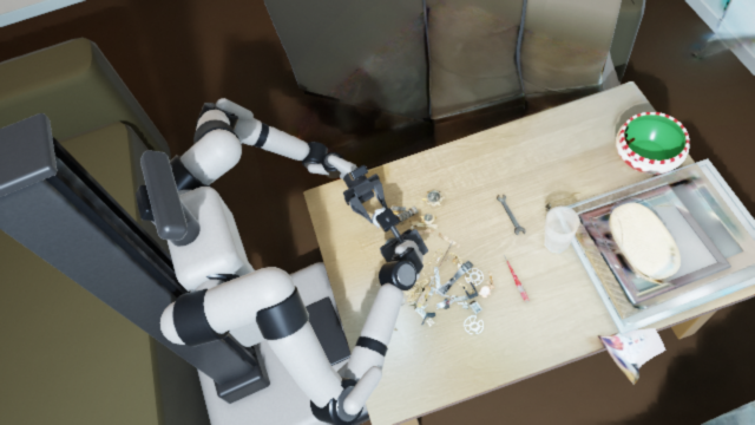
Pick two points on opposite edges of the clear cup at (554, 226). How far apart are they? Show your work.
Physical size ~ 7.2 cm
Edges: (545, 222), (573, 236)
Size in the image = sqrt((573 - 545)**2 + (236 - 222)**2) = 31 px
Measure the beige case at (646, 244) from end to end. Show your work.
Physical size ~ 20.1 cm
Edges: (621, 205), (668, 276)
Size in the image = sqrt((668 - 621)**2 + (276 - 205)**2) = 85 px
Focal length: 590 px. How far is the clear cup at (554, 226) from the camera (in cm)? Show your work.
Depth = focal length * physical size / size in the image = 590 * 7.2 / 31 = 137.0 cm
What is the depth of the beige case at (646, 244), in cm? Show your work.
Depth = focal length * physical size / size in the image = 590 * 20.1 / 85 = 139.5 cm
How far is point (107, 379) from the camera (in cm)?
149.9
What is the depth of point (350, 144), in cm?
228.2
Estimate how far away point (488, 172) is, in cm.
162.5
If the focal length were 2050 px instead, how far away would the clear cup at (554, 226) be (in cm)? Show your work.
Depth = focal length * physical size / size in the image = 2050 * 7.2 / 31 = 476.1 cm
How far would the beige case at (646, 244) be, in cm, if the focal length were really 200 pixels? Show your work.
Depth = focal length * physical size / size in the image = 200 * 20.1 / 85 = 47.3 cm
